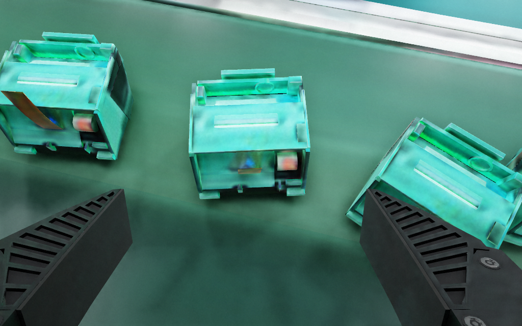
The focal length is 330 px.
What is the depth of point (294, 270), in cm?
21.5
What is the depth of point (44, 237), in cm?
10.7
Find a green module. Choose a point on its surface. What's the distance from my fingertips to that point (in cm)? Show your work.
Where the fingertips would meet: pixel (247, 192), depth ≈ 16.7 cm
Green module: pixel (255, 153), depth ≈ 20.3 cm
Ahead = object depth − fingertip depth = 20.3 − 16.7 = 3.6 cm
Right of the fingertips ≈ 0.3 cm
Down from the fingertips ≈ -2.1 cm
Total distance = √(ahead² + right² + down²) = √(3.6² + 0.3² + (-2.1)²) = 4.2 cm
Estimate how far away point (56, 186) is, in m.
0.235
